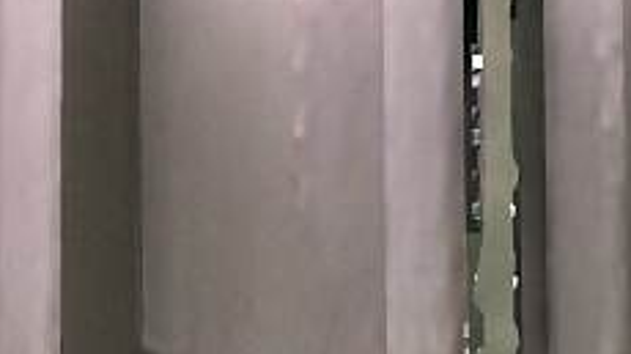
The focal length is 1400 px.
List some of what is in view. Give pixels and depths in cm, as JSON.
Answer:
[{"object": "memory stick", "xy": [500, 330], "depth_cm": 6.6}]

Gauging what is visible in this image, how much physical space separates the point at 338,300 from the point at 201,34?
2.5cm

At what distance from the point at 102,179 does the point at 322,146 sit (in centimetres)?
2.0

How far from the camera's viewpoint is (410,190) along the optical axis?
0.089 meters

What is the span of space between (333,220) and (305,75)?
0.48 inches

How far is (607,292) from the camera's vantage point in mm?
87

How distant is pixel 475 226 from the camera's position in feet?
0.370

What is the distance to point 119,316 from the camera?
0.107 m

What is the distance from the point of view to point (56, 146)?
9.2cm

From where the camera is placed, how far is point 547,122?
8.8cm

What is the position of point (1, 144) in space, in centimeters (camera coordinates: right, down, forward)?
(-2.0, -0.2, 9.2)

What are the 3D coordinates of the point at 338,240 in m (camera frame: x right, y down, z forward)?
(0.002, 0.005, 0.114)

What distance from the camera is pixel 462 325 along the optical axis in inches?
3.47

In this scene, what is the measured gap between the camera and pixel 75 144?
0.312 feet
